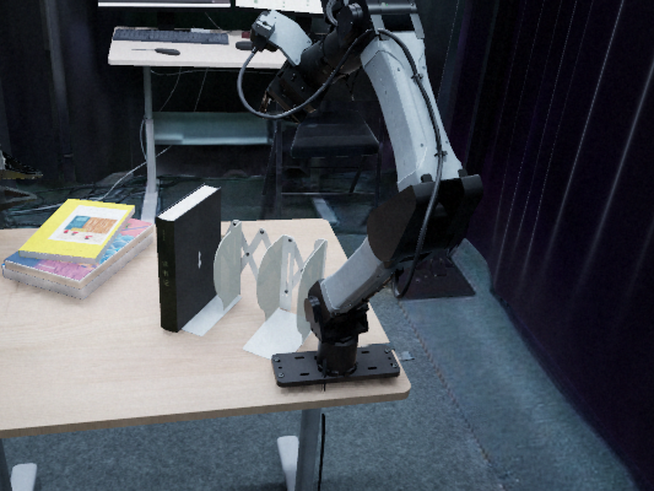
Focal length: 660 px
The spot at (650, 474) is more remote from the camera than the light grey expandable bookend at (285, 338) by 0.494 metres.
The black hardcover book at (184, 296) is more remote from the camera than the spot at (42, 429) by 0.193 metres.
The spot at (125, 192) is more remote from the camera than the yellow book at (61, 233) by 1.862 metres.
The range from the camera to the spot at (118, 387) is 0.998 metres.
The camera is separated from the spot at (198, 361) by 1.066 metres.
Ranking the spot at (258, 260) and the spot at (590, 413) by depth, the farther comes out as the spot at (590, 413).
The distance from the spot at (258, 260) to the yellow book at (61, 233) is 0.384 metres.
